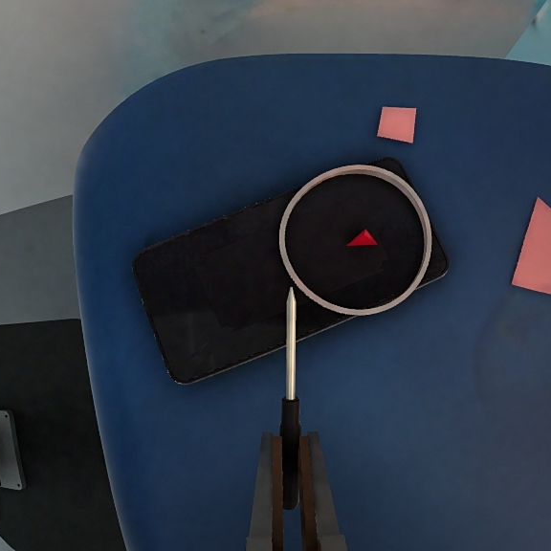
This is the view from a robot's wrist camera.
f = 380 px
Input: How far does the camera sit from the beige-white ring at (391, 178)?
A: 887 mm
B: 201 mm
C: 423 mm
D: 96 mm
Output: B
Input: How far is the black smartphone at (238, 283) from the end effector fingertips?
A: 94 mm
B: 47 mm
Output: A
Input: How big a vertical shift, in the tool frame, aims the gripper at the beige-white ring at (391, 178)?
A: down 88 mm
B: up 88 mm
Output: B
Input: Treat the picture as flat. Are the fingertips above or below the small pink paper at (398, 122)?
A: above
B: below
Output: B
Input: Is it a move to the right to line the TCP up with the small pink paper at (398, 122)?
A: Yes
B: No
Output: A
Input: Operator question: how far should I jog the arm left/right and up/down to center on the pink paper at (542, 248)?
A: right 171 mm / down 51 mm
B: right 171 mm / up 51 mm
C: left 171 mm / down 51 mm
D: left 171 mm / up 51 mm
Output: B
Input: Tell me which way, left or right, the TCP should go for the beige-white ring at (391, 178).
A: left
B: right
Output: B
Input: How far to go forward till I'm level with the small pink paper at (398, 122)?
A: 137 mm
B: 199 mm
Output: A
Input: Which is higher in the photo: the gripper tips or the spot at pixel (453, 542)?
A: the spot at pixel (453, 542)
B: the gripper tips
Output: B
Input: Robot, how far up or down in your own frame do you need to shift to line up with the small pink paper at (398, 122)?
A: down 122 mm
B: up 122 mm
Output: B
